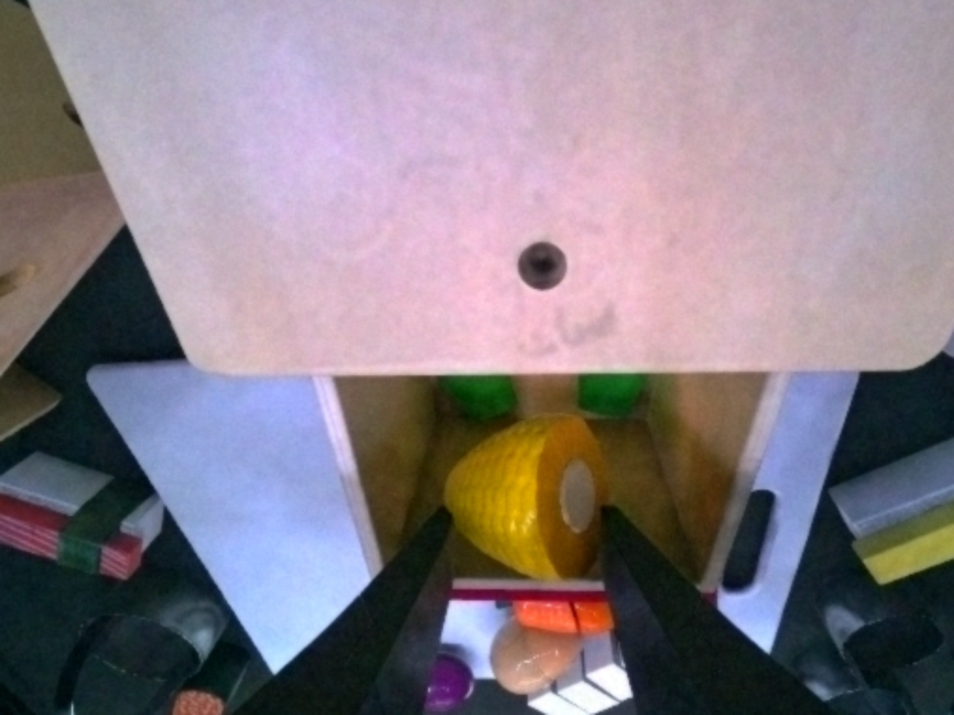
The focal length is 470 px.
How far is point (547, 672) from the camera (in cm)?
26.7
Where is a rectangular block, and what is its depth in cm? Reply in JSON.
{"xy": [932, 479], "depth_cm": 22.4}
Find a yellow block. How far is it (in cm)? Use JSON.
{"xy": [887, 554], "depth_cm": 22.2}
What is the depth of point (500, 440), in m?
0.108
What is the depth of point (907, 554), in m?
0.222
